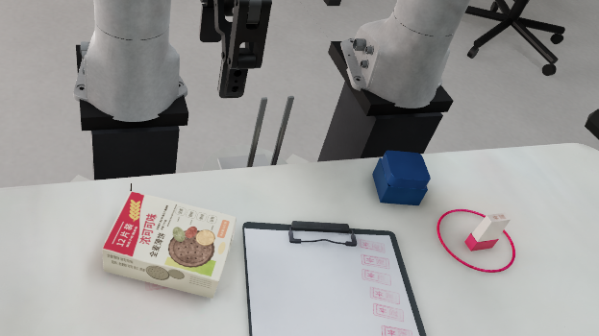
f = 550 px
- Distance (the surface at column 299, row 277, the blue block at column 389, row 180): 8.5 inches
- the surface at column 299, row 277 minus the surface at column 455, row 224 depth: -5.7 inches
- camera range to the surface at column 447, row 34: 37.3 inches
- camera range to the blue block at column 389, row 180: 33.0 inches
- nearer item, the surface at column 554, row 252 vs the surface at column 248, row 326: The surface at column 248, row 326
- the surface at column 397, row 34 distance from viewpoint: 38.0 inches
